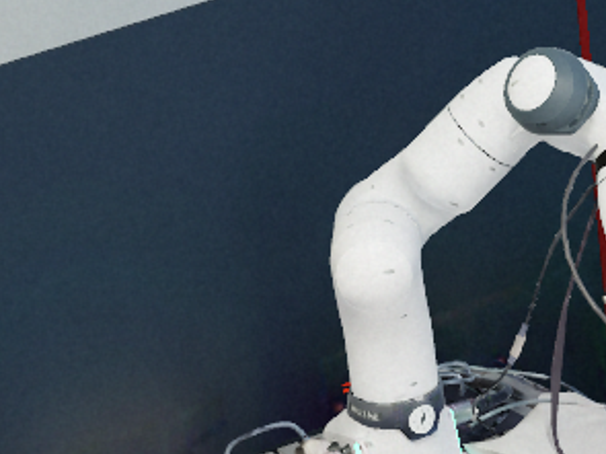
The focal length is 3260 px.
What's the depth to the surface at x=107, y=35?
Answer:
4.13 m
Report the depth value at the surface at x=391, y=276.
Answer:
3.93 m
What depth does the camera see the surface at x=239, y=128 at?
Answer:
4.27 m
